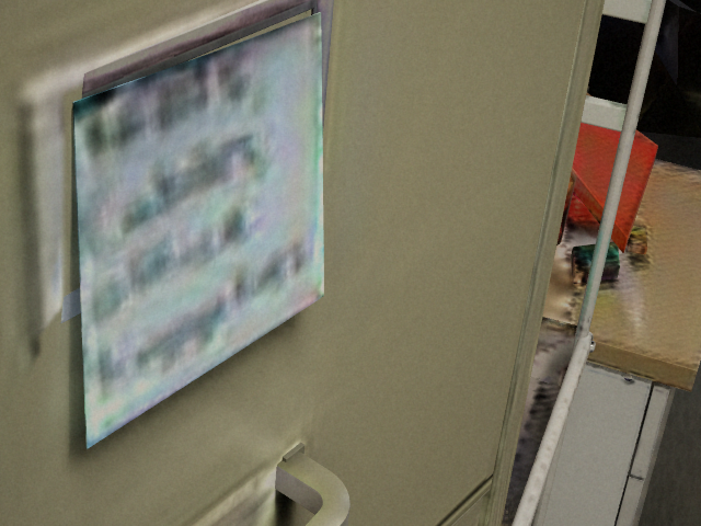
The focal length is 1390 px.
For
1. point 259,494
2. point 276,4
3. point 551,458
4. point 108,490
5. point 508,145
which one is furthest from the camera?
point 551,458

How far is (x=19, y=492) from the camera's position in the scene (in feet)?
0.936

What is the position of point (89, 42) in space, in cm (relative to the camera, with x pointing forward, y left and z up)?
(24.8, 4.7, 3.9)

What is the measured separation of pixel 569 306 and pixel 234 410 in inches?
42.73

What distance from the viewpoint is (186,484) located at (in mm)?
339

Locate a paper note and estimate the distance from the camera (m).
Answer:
[190, 170], 0.283 m

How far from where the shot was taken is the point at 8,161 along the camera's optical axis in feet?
0.799

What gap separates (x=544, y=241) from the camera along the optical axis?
469 mm

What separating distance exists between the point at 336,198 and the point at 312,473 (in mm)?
78

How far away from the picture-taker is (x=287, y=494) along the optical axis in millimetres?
376

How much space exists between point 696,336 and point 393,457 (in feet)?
3.260

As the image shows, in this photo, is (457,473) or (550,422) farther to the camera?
(550,422)

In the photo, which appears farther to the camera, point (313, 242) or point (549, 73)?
point (549, 73)

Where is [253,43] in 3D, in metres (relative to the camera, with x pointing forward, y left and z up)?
(0.285, 0.020, 0.045)

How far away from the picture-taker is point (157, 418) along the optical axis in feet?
1.037

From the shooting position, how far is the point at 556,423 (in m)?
1.152

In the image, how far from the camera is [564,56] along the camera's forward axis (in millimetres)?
420

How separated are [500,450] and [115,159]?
0.943 feet
